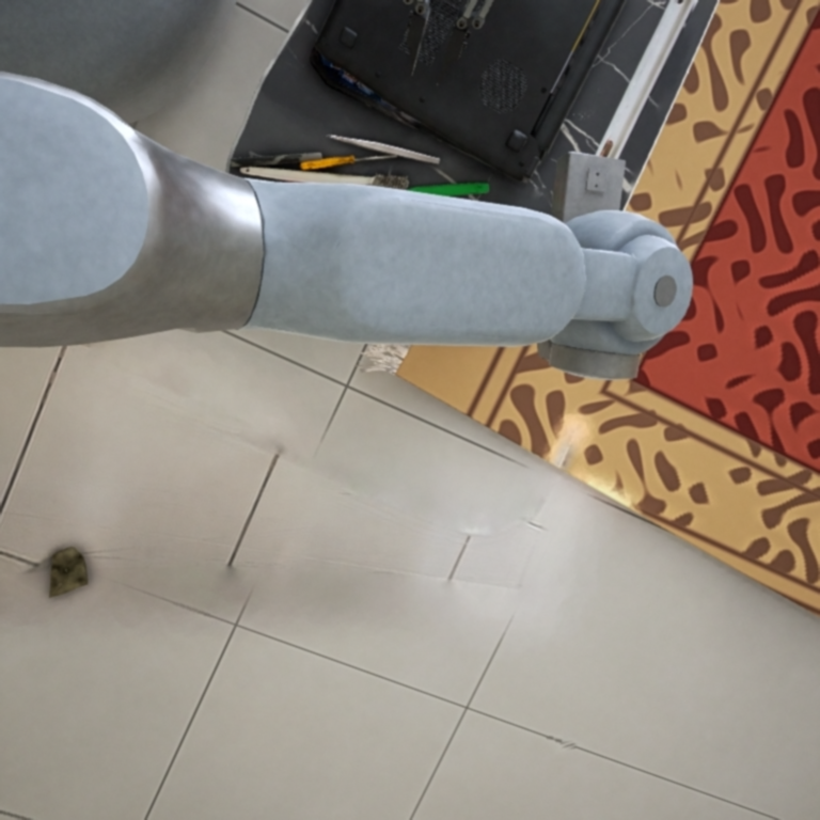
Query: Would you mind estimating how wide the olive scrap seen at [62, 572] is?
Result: 1.9 inches
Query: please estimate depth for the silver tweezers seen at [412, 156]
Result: 29.9 inches
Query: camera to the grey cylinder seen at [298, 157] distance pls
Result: 29.1 inches
